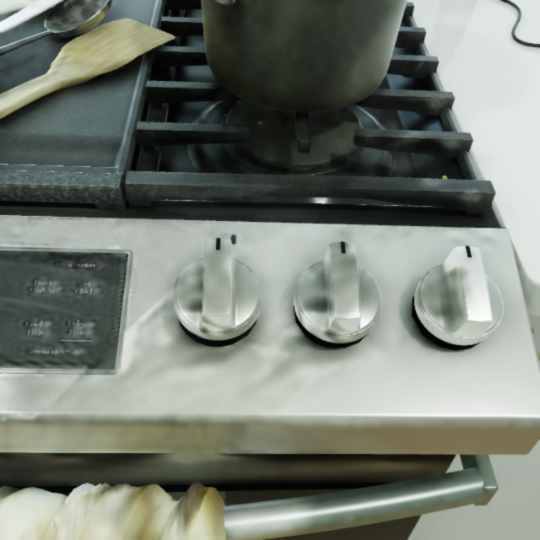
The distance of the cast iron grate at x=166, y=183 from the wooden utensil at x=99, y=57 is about 17.4 centimetres.
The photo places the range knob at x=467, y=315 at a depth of 34.5 centimetres.
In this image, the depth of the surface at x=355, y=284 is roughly 34.7 centimetres.
